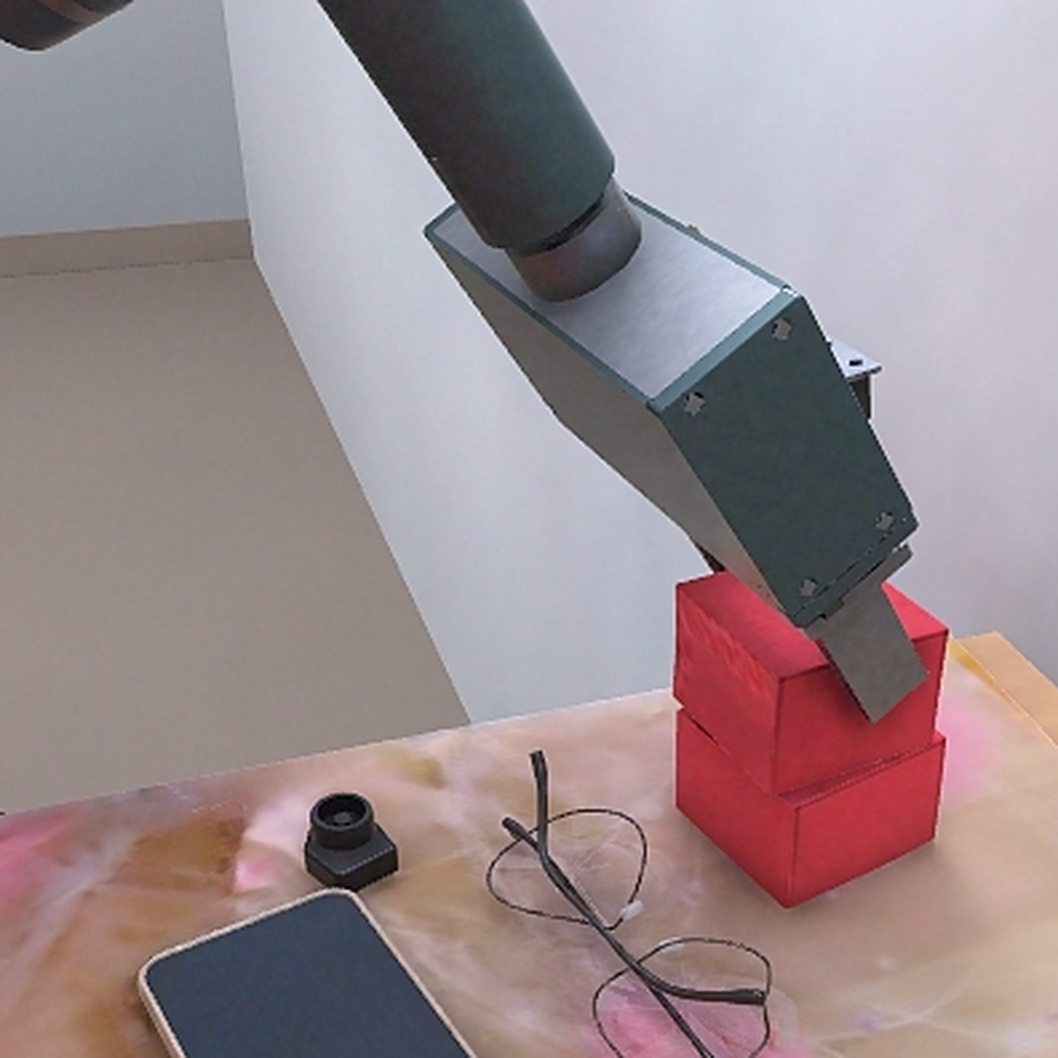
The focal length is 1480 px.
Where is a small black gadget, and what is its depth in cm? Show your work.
Location: (337, 832)
Endpoints: (305, 842), (392, 842)
Size in the image = 392 − 305 = 87 px
Real size ≈ 2.9 cm
Distance from the camera = focal length × real size ÷ size in the image = 1480 × 2.9 ÷ 87 = 49.3 cm
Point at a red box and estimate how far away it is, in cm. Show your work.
Location: (904, 786)
Endpoints: (676, 803), (937, 825)
Size in the image = √((937 − 676)² + (825 − 803)²) = 262 px
Real size ≈ 9.4 cm
Distance from the camera = focal length × real size ÷ size in the image = 1480 × 9.4 ÷ 262 = 53.1 cm
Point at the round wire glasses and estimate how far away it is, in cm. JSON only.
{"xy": [663, 1024], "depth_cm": 44.6}
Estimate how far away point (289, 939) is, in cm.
46.7
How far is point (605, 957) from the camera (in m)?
0.476
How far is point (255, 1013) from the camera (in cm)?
44.0
